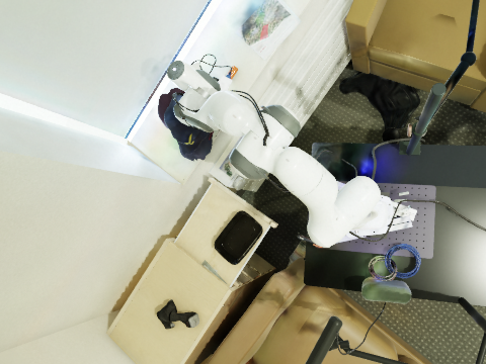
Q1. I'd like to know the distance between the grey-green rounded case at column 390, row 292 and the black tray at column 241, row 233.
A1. 68 centimeters

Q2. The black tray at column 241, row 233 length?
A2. 22 centimeters

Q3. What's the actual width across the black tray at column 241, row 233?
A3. 15 centimeters

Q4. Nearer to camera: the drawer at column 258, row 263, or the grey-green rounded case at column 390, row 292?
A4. The grey-green rounded case

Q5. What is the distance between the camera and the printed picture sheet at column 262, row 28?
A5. 167 centimeters

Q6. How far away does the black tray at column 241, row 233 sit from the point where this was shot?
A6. 169 centimeters

